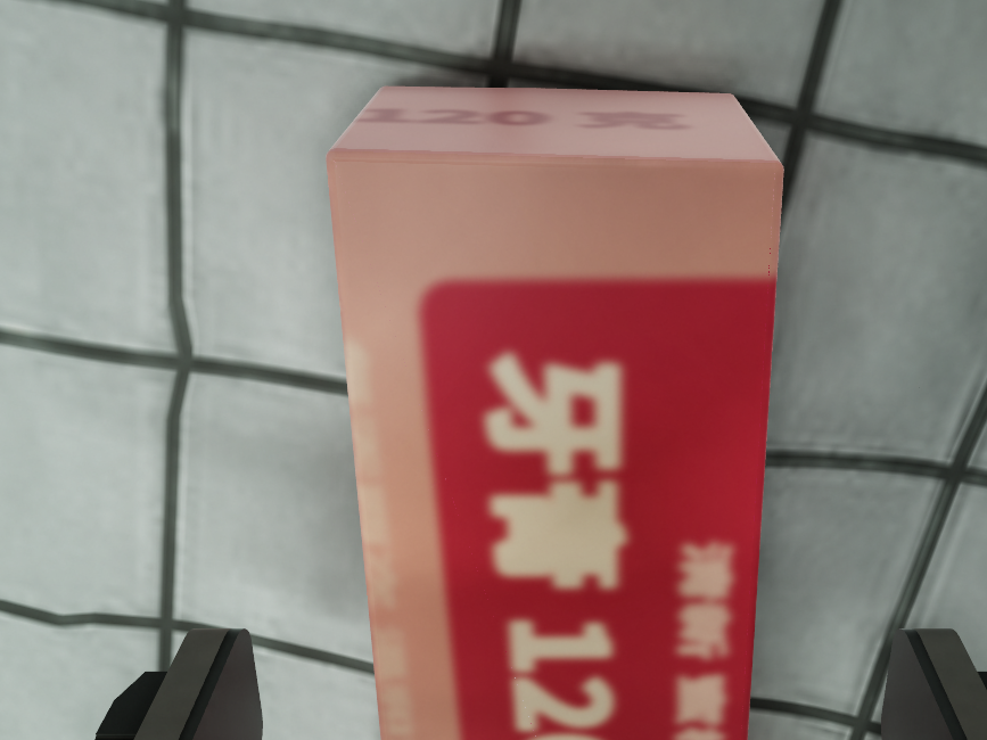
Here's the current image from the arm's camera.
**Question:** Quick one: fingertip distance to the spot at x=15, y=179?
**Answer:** Roughly 9.7 centimeters.

